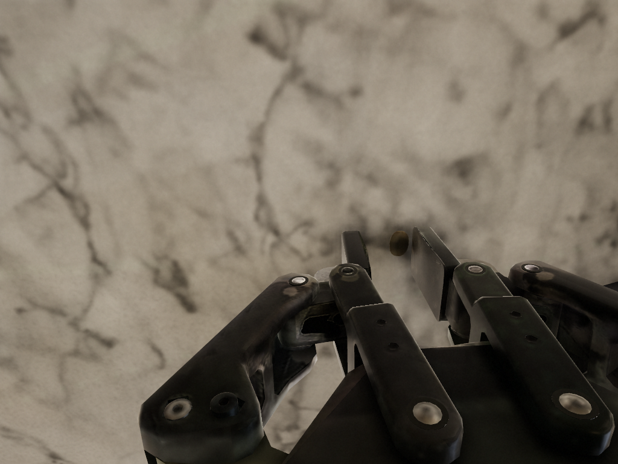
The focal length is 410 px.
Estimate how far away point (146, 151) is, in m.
0.16
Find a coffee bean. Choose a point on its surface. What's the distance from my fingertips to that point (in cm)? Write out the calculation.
Where the fingertips would meet: at (383, 248), depth ≈ 17.1 cm
Coffee bean: at (399, 248), depth ≈ 17.4 cm
Ahead = object depth - fingertip depth = 17.4 - 17.1 = 0.3 cm
Right of the fingertips ≈ 0.7 cm
Down from the fingertips ≈ 0.0 cm
Straight-line distance = sqrt(ahead^2 + right^2 + down^2) = sqrt(0.3^2 + 0.7^2 + 0.0^2) = 0.8 cm
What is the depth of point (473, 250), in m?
0.18
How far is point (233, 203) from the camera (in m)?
0.17
